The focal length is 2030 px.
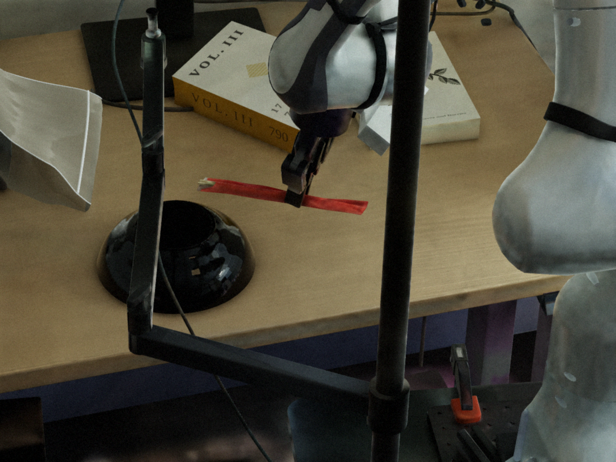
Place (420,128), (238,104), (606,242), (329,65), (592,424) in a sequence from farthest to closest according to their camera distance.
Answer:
(238,104) > (329,65) > (592,424) > (606,242) > (420,128)

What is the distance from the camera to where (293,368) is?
1.91m

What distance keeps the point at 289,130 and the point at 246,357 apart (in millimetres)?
844

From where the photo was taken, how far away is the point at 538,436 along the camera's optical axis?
204.0 cm

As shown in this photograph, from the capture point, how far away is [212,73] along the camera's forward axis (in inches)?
110.51

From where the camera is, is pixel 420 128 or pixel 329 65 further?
pixel 329 65

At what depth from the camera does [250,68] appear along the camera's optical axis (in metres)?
2.81

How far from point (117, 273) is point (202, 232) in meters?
0.12

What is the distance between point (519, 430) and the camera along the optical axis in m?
2.08

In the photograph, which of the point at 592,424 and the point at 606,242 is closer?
the point at 606,242

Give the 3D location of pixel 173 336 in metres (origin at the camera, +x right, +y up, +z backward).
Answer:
(-0.129, -0.101, -1.945)

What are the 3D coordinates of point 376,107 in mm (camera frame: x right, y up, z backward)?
(79, 143, -2356)

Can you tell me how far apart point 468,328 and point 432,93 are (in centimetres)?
50.9

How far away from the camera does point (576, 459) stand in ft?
6.54

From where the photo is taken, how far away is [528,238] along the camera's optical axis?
72.93 inches

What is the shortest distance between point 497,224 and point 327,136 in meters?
0.54

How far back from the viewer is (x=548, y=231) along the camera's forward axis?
1848mm

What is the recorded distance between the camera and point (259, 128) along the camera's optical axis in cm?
276.1

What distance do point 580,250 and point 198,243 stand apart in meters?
0.73

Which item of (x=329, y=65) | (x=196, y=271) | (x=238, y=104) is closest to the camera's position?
(x=329, y=65)

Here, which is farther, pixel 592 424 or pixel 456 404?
pixel 456 404

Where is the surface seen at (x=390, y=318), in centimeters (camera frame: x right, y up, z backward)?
(7.4, -7.8, -181.5)

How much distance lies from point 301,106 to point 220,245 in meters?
0.35
